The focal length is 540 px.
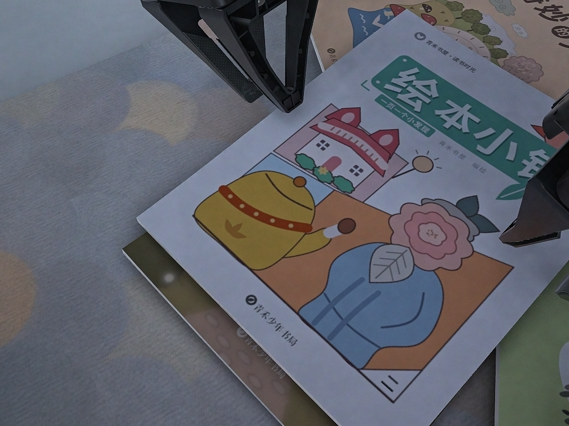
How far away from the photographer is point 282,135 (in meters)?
0.310

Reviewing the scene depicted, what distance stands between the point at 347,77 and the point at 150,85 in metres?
0.137

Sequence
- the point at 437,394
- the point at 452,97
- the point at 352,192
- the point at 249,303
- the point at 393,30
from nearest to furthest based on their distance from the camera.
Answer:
1. the point at 437,394
2. the point at 249,303
3. the point at 352,192
4. the point at 452,97
5. the point at 393,30

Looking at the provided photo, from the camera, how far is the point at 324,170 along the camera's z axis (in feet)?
0.974

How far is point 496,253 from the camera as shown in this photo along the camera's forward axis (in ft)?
0.865

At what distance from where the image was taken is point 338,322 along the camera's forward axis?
250 mm

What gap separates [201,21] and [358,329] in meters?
0.276

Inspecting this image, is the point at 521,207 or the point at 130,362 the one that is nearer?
the point at 521,207

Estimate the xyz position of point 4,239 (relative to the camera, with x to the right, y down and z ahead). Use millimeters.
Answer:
(-156, 15, 300)

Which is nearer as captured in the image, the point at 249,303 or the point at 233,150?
the point at 249,303

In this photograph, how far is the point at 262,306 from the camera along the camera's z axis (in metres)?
0.256

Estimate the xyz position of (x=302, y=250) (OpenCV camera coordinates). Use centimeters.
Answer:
(0.9, 1.9, 27.2)

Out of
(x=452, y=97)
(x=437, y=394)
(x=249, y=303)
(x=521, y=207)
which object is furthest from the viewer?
(x=452, y=97)

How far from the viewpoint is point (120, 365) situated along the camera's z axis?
0.259 meters

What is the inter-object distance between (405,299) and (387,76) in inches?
5.73

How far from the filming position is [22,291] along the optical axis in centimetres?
28.2

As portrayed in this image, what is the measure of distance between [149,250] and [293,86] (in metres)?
0.117

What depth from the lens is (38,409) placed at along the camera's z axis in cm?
24.8

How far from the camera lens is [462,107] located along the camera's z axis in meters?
0.315

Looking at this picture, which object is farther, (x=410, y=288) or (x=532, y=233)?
(x=410, y=288)

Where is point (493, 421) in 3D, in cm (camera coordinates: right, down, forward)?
(9.5, 9.5, 24.5)

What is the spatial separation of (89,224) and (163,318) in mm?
75

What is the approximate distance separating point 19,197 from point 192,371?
153 mm
